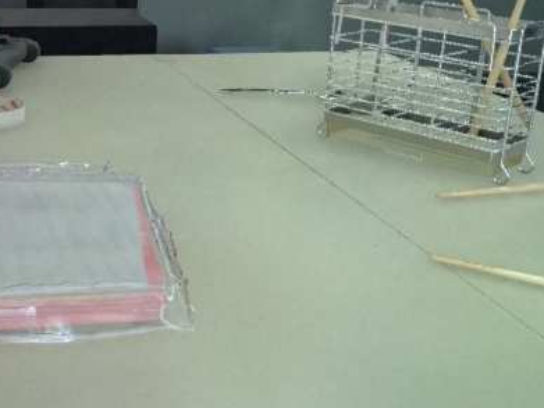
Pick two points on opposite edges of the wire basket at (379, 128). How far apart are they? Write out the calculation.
True span ~ 20.8 cm
Opposite edges: (328, 65), (538, 91)
Apparent span = sqrt((538 - 328)**2 + (91 - 65)**2) = 212 px
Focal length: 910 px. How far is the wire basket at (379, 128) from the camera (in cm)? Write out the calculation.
Distance = focal length * true span / apparent span = 910 * 20.8 / 212 = 89.3 cm
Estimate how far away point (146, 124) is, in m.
1.03
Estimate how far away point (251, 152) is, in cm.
93.9
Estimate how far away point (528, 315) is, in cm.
60.5
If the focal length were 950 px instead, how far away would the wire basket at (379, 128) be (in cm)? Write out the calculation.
Distance = focal length * true span / apparent span = 950 * 20.8 / 212 = 93.2 cm
